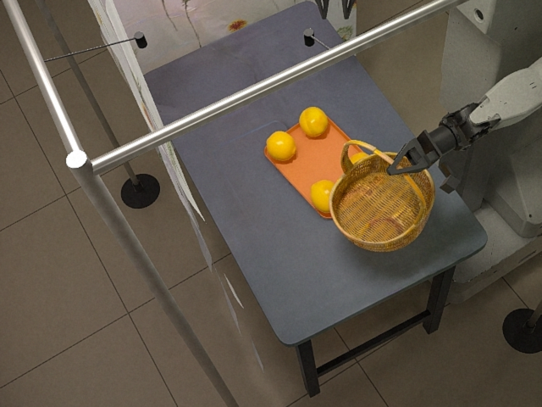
The camera's distance to the yellow citrus fruit at (280,143) comes out to 1.97 m.
Along the camera's viewing axis, the wicker basket at (336,194) is 1.79 m out.
Of the surface at (17,90) and the surface at (516,342), the one sitting further away is the surface at (17,90).
Between the surface at (454,156) and the surface at (529,96), the object deeper in the scene is the surface at (454,156).
The surface at (485,270) lies at roughly 2.35 m from the camera.
Measured from the camera, the surface at (379,371) is 2.47 m away.
The range from the camera to the surface at (71,390) is 2.55 m.
